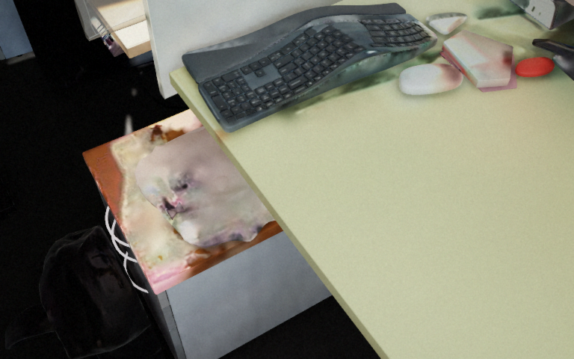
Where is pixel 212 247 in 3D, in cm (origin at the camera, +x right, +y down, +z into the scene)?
(-15.3, 13.9, 129.1)

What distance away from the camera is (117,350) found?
1550mm

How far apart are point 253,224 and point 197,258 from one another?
134 mm

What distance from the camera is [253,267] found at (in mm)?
1416

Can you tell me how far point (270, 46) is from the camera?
1.133m

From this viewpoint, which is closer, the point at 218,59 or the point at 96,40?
the point at 218,59

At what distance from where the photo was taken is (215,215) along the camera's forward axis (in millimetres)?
1313

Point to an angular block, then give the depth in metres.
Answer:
(477, 66), 1.110 metres

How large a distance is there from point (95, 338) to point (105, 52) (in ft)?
4.080

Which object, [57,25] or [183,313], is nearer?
[183,313]

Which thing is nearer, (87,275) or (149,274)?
(149,274)

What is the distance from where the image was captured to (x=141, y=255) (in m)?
1.276

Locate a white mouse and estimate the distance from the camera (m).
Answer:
(422, 84), 1.074 m

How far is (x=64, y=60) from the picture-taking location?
2.230 m

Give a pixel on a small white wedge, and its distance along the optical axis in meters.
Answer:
[443, 24], 1.184 meters

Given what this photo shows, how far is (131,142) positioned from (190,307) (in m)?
0.402

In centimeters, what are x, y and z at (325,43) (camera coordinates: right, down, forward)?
(6.8, -24.1, 111.0)

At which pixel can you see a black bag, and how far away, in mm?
[96, 320], 1362 mm

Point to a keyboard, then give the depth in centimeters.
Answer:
(249, 89), 107.2 centimeters

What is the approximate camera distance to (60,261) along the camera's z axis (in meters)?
1.430

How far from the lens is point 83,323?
1.377m

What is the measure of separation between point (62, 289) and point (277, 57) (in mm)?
733
